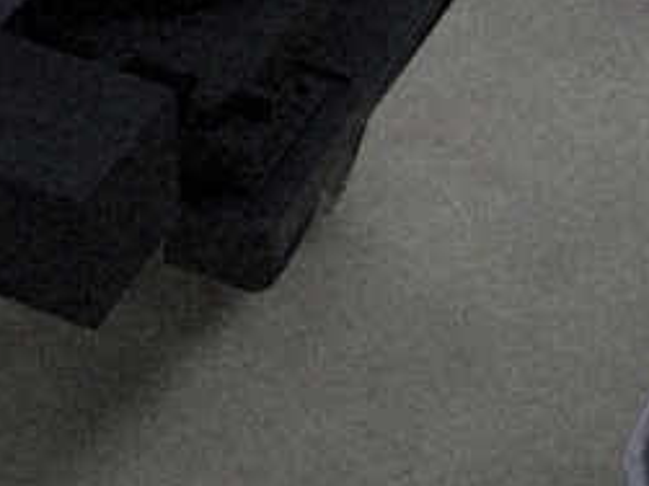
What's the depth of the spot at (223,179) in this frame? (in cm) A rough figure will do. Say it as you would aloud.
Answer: Twenty-six centimetres
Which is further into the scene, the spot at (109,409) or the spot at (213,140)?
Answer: The spot at (109,409)
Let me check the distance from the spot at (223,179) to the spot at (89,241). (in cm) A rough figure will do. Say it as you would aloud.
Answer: Seven centimetres
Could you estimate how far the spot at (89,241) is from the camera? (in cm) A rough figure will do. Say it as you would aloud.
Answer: Nineteen centimetres
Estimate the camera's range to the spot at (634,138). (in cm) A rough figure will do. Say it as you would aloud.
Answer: Forty-one centimetres
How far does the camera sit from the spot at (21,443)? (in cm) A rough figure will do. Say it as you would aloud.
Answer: Thirty-three centimetres
